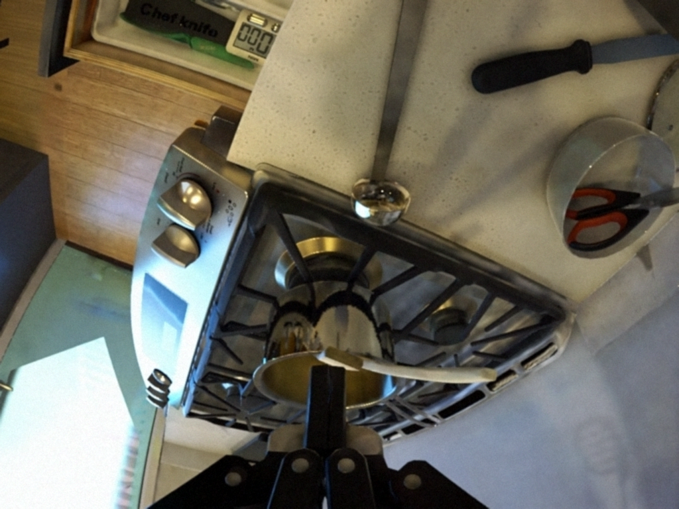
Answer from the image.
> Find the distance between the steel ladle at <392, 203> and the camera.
Approx. 13.7 inches.
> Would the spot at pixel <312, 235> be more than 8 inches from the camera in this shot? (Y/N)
Y.
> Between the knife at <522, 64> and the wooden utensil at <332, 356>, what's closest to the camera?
The wooden utensil.
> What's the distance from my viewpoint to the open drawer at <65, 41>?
Approx. 10.2 inches.
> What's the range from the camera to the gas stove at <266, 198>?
Approx. 12.3 inches.
